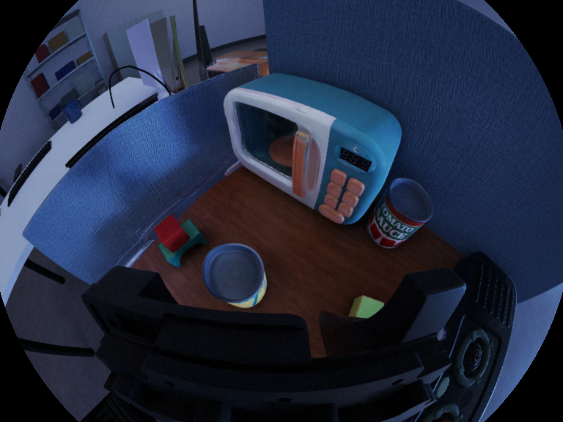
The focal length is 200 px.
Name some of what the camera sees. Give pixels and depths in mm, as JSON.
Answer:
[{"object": "green block", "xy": [193, 241], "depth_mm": 242}, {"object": "red cube", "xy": [171, 236], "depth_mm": 209}, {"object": "pineapple can", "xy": [232, 261], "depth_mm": 209}, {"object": "tomato sauce can", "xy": [405, 206], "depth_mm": 219}, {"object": "blue mug", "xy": [74, 113], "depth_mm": 480}]

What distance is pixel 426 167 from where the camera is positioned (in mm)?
224

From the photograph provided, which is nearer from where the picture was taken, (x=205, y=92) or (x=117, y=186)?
(x=117, y=186)

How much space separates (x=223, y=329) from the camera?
33 mm

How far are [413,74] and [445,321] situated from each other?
23.8 cm

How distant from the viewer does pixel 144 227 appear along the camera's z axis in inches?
15.29

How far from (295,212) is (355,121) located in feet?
0.527

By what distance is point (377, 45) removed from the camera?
15.5cm

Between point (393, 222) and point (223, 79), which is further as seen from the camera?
point (223, 79)

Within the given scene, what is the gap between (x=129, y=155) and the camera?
1.003ft

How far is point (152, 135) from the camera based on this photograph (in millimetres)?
322

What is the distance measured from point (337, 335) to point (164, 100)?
439 millimetres

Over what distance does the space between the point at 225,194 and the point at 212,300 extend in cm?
16.4

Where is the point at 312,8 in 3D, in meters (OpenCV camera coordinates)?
(0.039, -0.251, 0.157)

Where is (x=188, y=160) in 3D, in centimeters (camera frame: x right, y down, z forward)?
(-21.0, -11.4, 41.5)

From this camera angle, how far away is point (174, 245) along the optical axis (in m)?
0.220

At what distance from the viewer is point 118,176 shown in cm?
30.2
